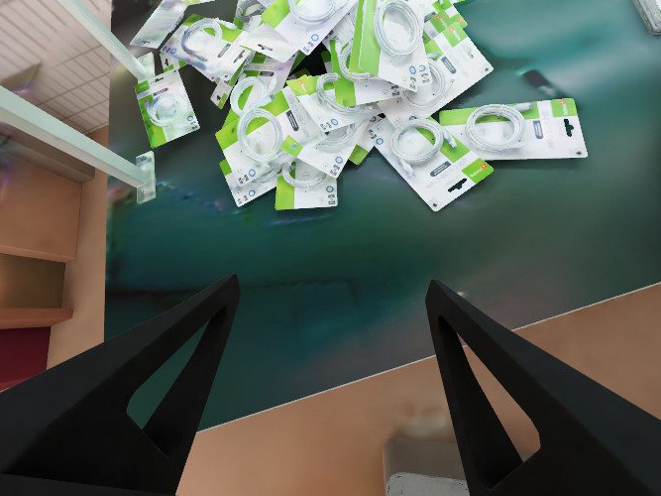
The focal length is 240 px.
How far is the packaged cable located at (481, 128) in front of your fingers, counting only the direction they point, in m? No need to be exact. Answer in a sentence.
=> The forward distance from the fingertips along the gripper's pointing direction to the packaged cable located at (481, 128) is 0.34 m.
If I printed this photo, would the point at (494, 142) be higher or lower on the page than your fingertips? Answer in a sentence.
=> The point at (494, 142) is higher in the photo.
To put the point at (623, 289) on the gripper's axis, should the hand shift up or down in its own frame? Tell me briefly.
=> Go down.
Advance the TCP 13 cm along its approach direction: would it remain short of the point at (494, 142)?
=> yep
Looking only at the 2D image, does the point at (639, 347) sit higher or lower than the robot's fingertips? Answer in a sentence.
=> The point at (639, 347) is lower in the 2D image.
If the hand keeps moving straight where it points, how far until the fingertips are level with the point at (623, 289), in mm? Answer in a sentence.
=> Measured along the approach axis, the fingertips are short of the point at (623, 289) by 149 mm.
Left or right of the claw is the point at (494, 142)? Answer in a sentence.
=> For alignment with the point at (494, 142), the direction of travel is right.
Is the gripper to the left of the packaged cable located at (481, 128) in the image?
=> yep
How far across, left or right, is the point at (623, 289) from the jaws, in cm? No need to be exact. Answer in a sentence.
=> Laterally, the point at (623, 289) lies away from the gripper tips by 34 cm right.
